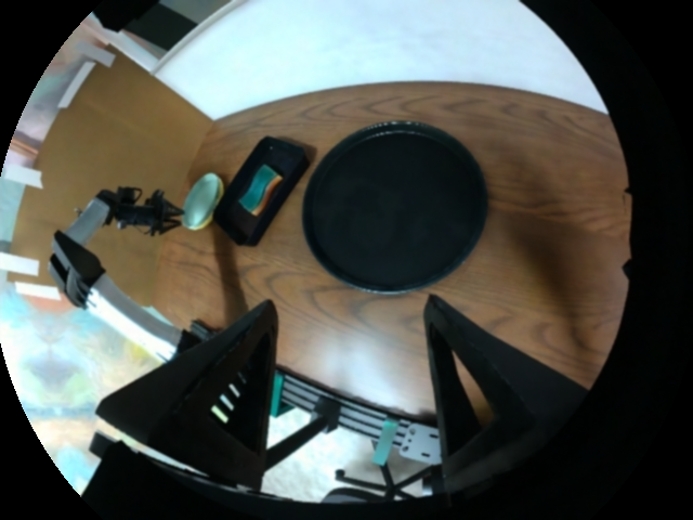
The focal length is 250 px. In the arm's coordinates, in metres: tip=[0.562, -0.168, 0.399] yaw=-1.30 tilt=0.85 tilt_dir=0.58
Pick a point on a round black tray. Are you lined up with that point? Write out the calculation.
Round black tray: at (426, 219)
Where the gripper would land if it went straight down: (417, 312)
Offset right in the picture: about 0.028 m
Offset up in the picture: about 0.161 m
Picture right, in the arm's axes = (cos(yaw), sin(yaw)) = (cos(-1.30), sin(-1.30)) = (0.267, -0.964)
Picture up, in the arm's axes = (-sin(yaw), cos(yaw)) = (0.964, 0.267)
Move = offset right * picture right + offset up * picture up = 0.028 * (0.267, -0.964) + 0.161 * (0.964, 0.267) = (0.163, 0.016) m
Target = tip + move = (0.562, -0.168) + (0.163, 0.016) = (0.725, -0.152) m
Distance to move = sqrt(0.163^2 + 0.016^2) = 0.164 m
Lined up (within 0.02 m)? 0.164 >= 0.02, so no
